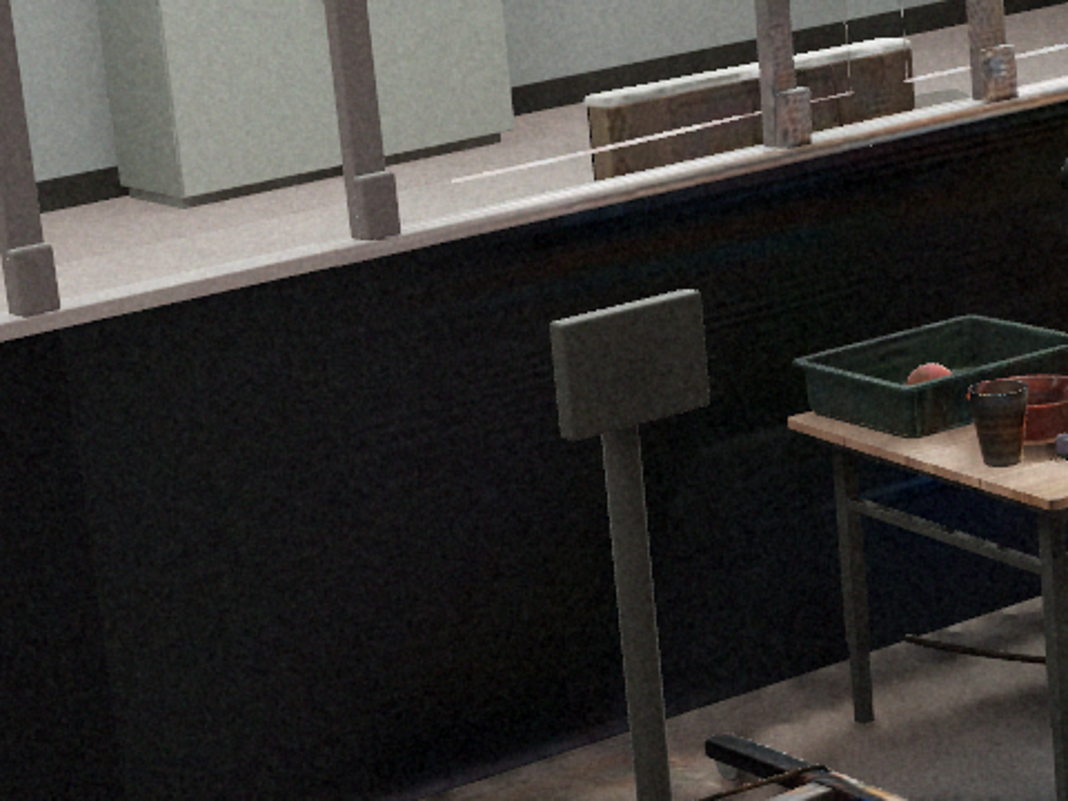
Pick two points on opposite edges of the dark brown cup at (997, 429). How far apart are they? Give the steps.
Actual size ≈ 11.5 cm
Edges: (997, 381), (997, 466)
Size in the image = 466 - 381 = 85 px
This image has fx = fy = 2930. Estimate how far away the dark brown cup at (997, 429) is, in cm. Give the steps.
Depth = focal length · actual size / size in the image = 2930 · 11.5 / 85 = 396.4 cm
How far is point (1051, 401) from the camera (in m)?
3.868
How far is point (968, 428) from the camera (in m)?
3.913
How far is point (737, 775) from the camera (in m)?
3.971
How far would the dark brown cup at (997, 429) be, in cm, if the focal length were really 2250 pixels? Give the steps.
Depth = focal length · actual size / size in the image = 2250 · 11.5 / 85 = 304.4 cm
